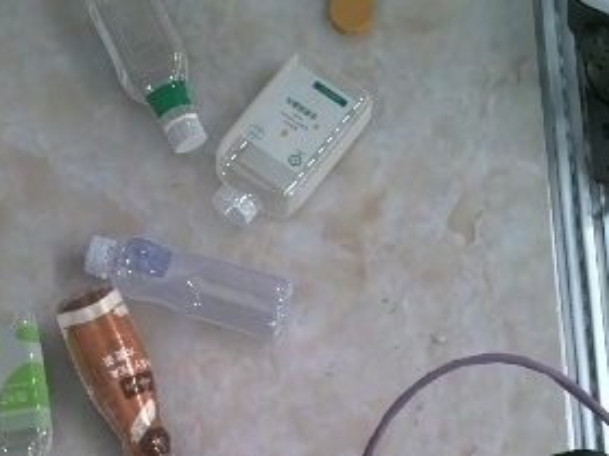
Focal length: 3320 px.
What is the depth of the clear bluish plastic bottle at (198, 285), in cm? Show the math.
True span ≈ 16.4 cm
Edges: (100, 257), (288, 311)
Span in the image = √((288 − 100)² + (311 − 257)²) = 196 px
Distance from the camera = focal length × true span / span in the image = 3320 × 16.4 / 196 = 277.8 cm
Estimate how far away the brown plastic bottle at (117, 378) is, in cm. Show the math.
True span ≈ 5.6 cm
Edges: (87, 391), (150, 365)
Span in the image = √((150 − 87)² + (391 − 365)²) = 68 px
Distance from the camera = focal length × true span / span in the image = 3320 × 5.6 / 68 = 273.4 cm
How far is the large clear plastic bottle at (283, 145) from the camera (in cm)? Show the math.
True span ≈ 14.1 cm
Edges: (240, 198), (341, 74)
Span in the image = √((341 − 240)² + (198 − 74)²) = 160 px
Distance from the camera = focal length × true span / span in the image = 3320 × 14.1 / 160 = 292.6 cm
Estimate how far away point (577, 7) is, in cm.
272.6
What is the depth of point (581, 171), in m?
2.846
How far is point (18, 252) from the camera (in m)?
2.820
